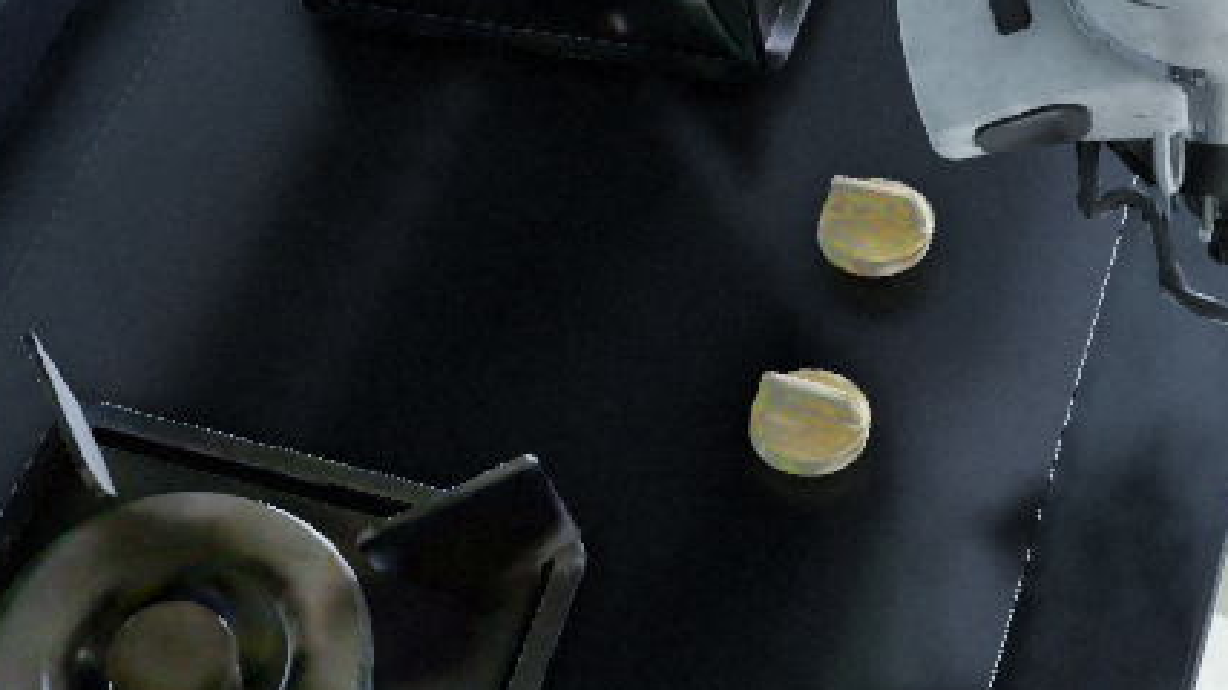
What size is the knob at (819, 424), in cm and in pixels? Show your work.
Actual size ≈ 4.1 cm
Opposite edges: (751, 424), (867, 424)
Size in the image = 867 − 751 = 116 px
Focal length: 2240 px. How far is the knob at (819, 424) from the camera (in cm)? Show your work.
Depth = focal length × actual size ÷ size in the image = 2240 × 4.1 ÷ 116 = 79.2 cm
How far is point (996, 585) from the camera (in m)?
0.766
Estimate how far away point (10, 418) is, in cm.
86.7
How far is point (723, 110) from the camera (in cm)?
90.7
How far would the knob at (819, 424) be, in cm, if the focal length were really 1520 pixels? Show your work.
Depth = focal length × actual size ÷ size in the image = 1520 × 4.1 ÷ 116 = 53.7 cm
